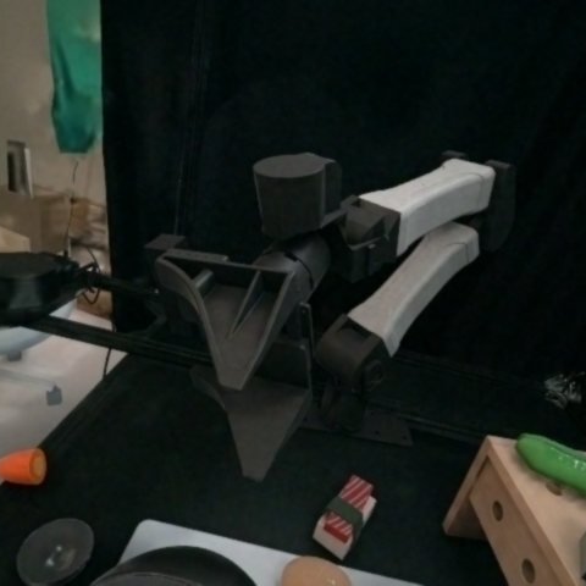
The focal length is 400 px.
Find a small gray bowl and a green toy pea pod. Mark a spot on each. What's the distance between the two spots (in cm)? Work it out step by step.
Small gray bowl: at (42, 552), depth ≈ 32.5 cm
Green toy pea pod: at (568, 469), depth ≈ 33.9 cm
Offset in the image plane ≈ 43.7 cm
Depth offset = 33.9 - 32.5 = 1.4 cm
Total distance = √(offset in the image plane² + depth offset²) = √(43.7² + 1.4²) = 43.7 cm
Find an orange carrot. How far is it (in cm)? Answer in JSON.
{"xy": [27, 460], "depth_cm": 37.0}
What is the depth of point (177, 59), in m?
0.639
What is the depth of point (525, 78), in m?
0.593
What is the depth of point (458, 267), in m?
0.548
